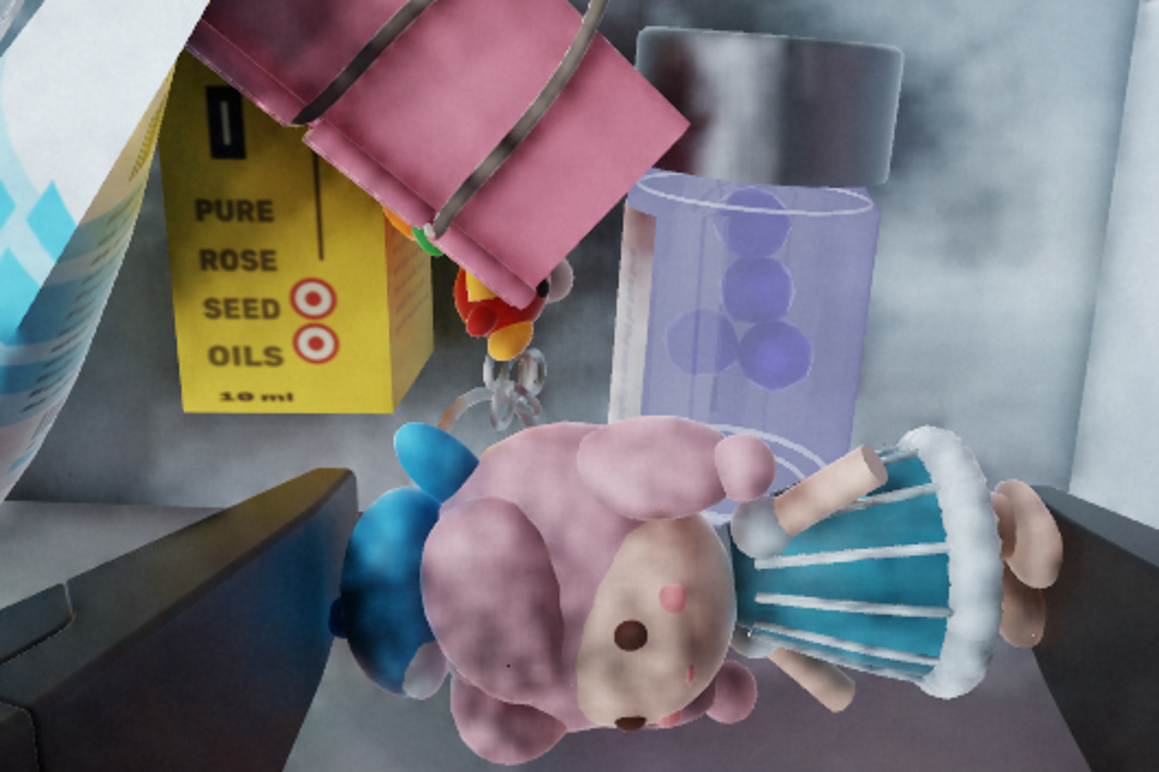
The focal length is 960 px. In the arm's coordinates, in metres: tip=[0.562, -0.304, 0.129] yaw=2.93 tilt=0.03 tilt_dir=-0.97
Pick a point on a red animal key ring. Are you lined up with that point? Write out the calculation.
Red animal key ring: pixel (486, 313)
Spot straight below the gripper: (659, 422)
Error right in the image ≈ -0.025 m
Error up in the image ≈ 0.014 m
Image right, in the arm's axes = (cos(yaw), sin(yaw)) = (cos(2.93), sin(2.93)) = (-0.978, 0.210)
Image up, in the arm's axes = (-sin(yaw), cos(yaw)) = (-0.210, -0.978)
Move = error right * image right + error up * image up = -0.025 * (-0.978, 0.210) + 0.014 * (-0.210, -0.978) = (0.022, -0.019) m
Goal = tip + move = (0.562, -0.304) + (0.022, -0.019) = (0.584, -0.323) m
Length of the move = sqrt(0.022^2 + (-0.019)^2) = 0.029 m
Lined up (within 0.02 m)? 0.029 >= 0.02, so no
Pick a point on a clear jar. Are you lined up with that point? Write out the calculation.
Clear jar: pixel (808, 141)
Spot straight below the gripper: (659, 422)
Error right in the image ≈ 0.017 m
Error up in the image ≈ 0.040 m
Image right, in the arm's axes = (cos(yaw), sin(yaw)) = (cos(2.93), sin(2.93)) = (-0.978, 0.210)
Image up, in the arm's axes = (-sin(yaw), cos(yaw)) = (-0.210, -0.978)
Move = error right * image right + error up * image up = 0.017 * (-0.978, 0.210) + 0.040 * (-0.210, -0.978) = (-0.025, -0.036) m
Goal = tip + move = (0.562, -0.304) + (-0.025, -0.036) = (0.537, -0.340) m
Length of the move = sqrt((-0.025)^2 + (-0.036)^2) = 0.044 m
Lined up (within 0.02 m)? 0.044 >= 0.02, so no
